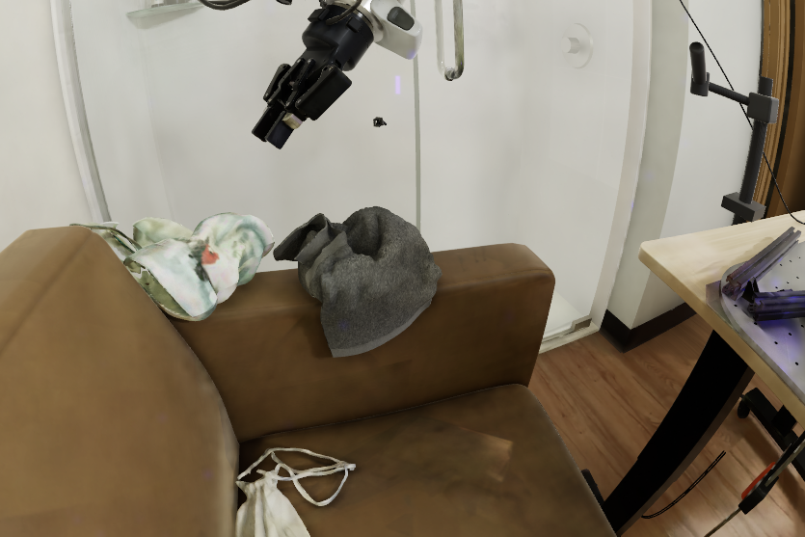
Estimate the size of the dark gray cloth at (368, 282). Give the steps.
Real size ≈ 17.3 cm
Opposite edges: (333, 222), (399, 333)
Size in the image = √((399 - 333)² + (333 - 222)²) = 129 px
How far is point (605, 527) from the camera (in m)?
0.362
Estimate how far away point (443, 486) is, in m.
0.470
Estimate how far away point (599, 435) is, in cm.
93.7
